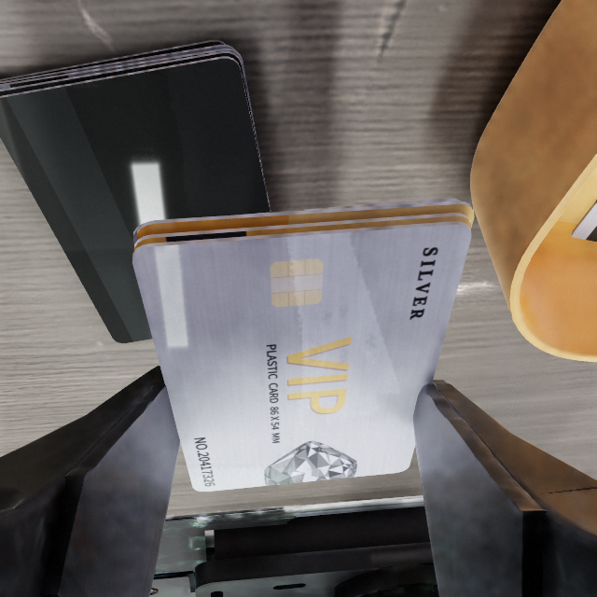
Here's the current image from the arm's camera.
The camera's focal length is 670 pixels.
the silver credit card near [342, 320] z distance from camera: 4.8 in.
depth at the gold credit card near [316, 215]: 4.1 in.
distant one of the spot at pixel [119, 17], the spot at pixel [576, 502]: The spot at pixel [119, 17].
